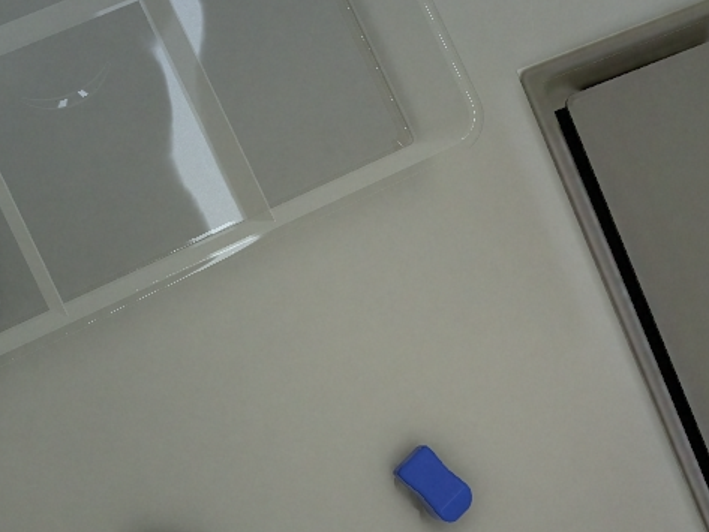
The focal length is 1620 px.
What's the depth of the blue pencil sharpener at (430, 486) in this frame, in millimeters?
728 mm
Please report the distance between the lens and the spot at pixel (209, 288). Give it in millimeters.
729 mm
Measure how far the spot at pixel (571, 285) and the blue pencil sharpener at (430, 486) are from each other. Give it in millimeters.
122 mm
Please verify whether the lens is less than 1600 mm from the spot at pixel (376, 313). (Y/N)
Y
